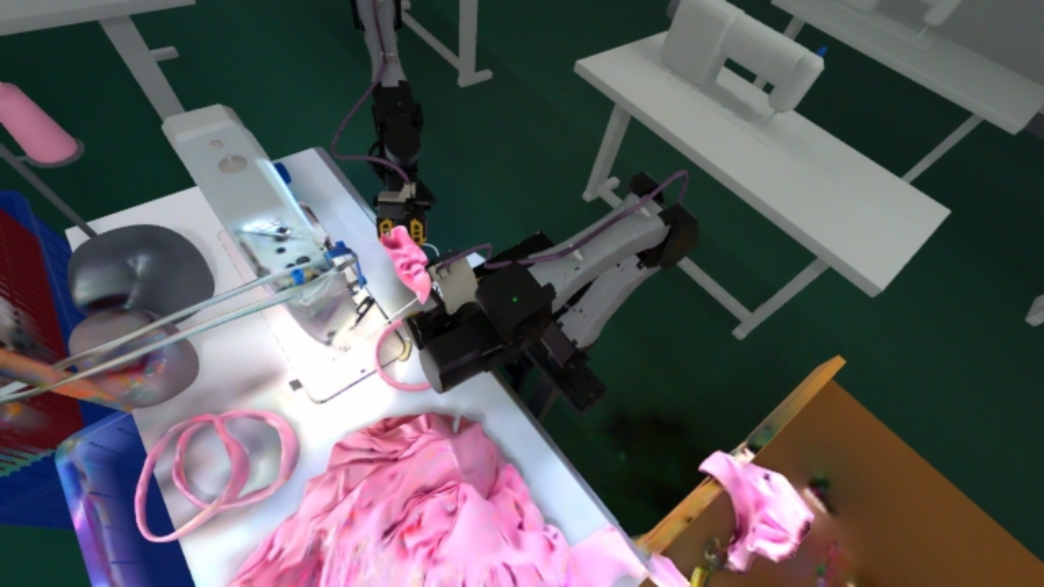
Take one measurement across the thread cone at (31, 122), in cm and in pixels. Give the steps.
Physical size ~ 6.2 cm
Edges: (14, 139), (43, 111)
Apparent size = sqrt((43 - 14)**2 + (139 - 111)**2) = 40 px
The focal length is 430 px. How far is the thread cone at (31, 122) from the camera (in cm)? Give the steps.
Depth = focal length * physical size / apparent size = 430 * 6.2 / 40 = 66.7 cm
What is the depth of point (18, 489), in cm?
96.6
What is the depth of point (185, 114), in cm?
78.1
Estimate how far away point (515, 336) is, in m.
0.469
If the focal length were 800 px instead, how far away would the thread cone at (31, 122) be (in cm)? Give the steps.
Depth = focal length * physical size / apparent size = 800 * 6.2 / 40 = 124.0 cm
